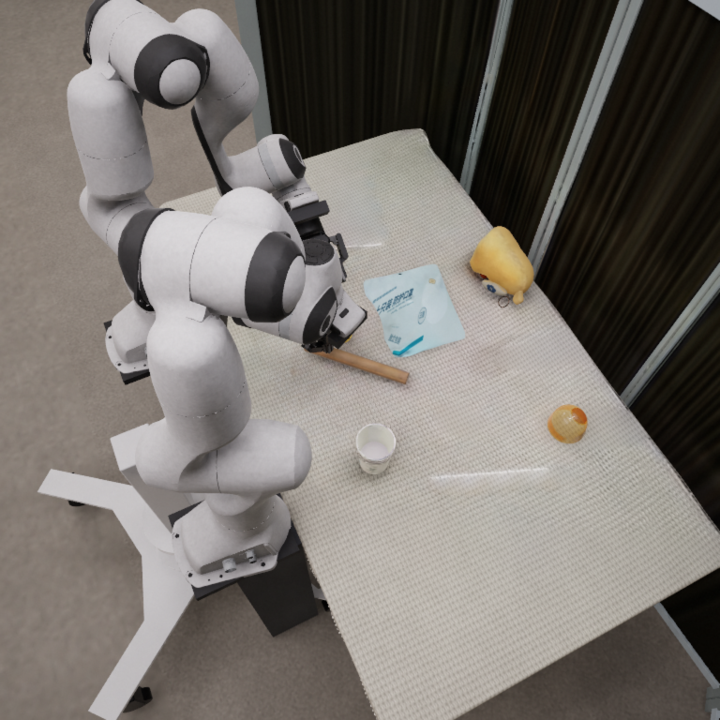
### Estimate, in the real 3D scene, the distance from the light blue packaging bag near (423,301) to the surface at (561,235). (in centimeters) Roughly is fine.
37 cm

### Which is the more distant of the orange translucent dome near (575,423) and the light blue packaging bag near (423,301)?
the light blue packaging bag

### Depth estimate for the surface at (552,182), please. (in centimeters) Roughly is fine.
148 cm

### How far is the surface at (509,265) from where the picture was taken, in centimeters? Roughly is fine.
148 cm

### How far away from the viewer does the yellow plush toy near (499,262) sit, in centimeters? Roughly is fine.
149 cm

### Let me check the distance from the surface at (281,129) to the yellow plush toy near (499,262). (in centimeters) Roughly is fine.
123 cm

